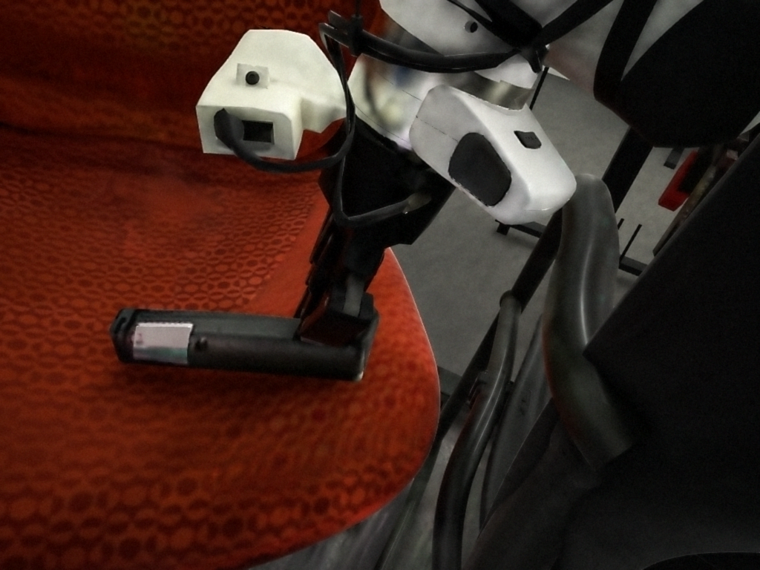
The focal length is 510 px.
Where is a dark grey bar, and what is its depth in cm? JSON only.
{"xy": [162, 332], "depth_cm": 34.9}
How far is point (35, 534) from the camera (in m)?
0.292
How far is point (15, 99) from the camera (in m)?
0.529
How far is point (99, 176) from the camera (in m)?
0.580
